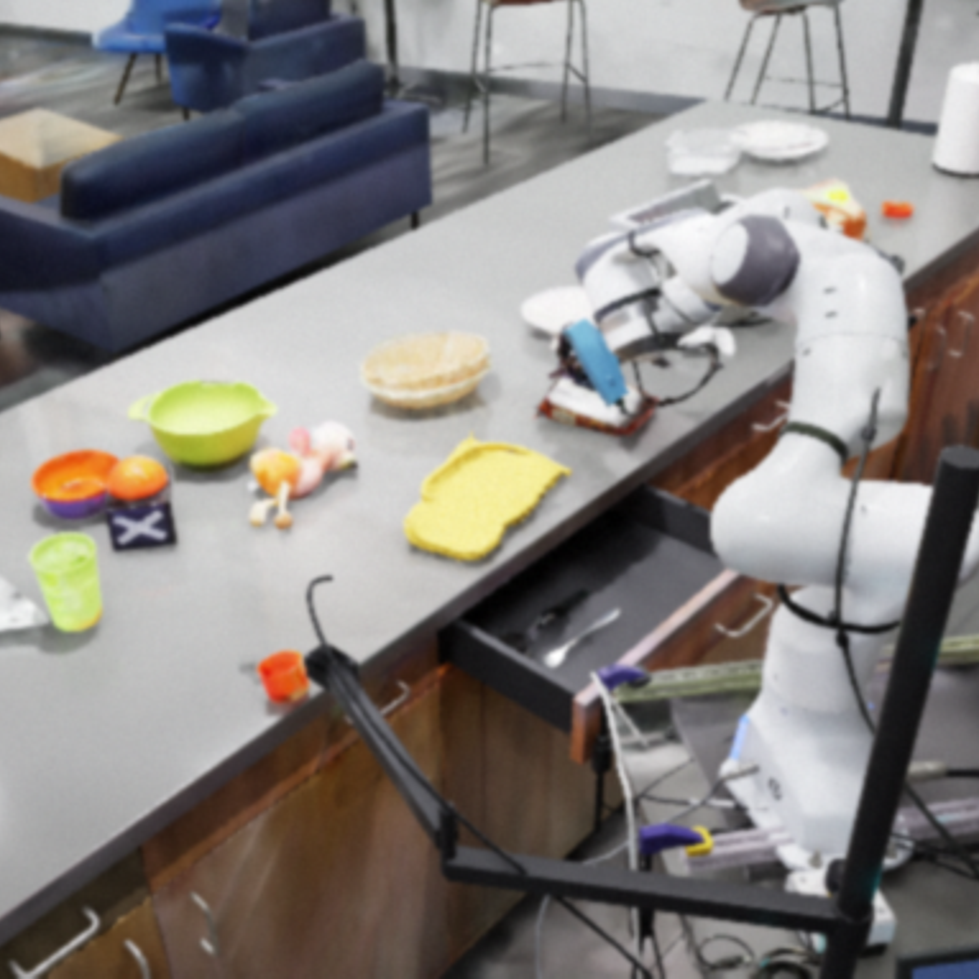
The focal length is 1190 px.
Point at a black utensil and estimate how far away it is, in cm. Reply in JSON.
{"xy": [573, 601], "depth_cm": 177.3}
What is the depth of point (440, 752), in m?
1.780
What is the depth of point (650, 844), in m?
1.260
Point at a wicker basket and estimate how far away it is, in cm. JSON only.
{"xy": [394, 366], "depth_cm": 212.1}
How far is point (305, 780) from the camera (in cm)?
156.1
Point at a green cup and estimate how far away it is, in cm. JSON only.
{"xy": [72, 573], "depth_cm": 155.0}
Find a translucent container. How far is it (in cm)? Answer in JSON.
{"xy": [696, 149], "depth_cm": 284.9}
